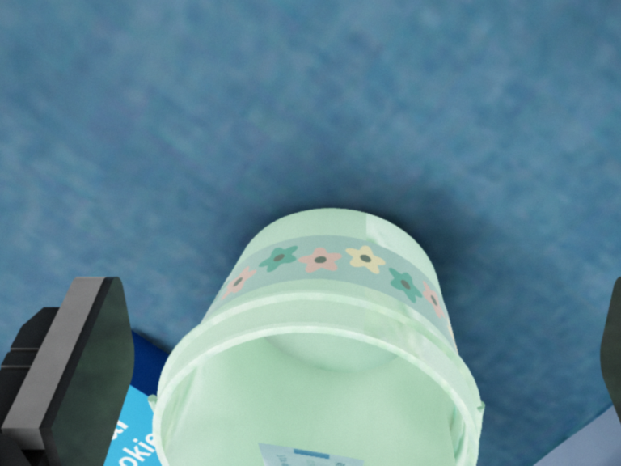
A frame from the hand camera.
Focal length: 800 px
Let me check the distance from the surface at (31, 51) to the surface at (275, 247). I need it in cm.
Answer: 14.9 centimeters
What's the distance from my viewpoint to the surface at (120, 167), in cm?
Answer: Estimated at 42.2 centimeters.
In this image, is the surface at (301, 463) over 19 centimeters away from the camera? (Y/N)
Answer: Y
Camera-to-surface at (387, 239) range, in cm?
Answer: About 40.5 centimeters from the camera.
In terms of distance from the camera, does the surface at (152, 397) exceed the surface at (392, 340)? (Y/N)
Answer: Y
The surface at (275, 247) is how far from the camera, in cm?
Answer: Roughly 39.5 centimeters.
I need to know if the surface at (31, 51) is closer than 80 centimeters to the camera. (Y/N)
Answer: Y
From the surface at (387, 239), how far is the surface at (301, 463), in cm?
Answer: The distance is about 11.7 centimeters.
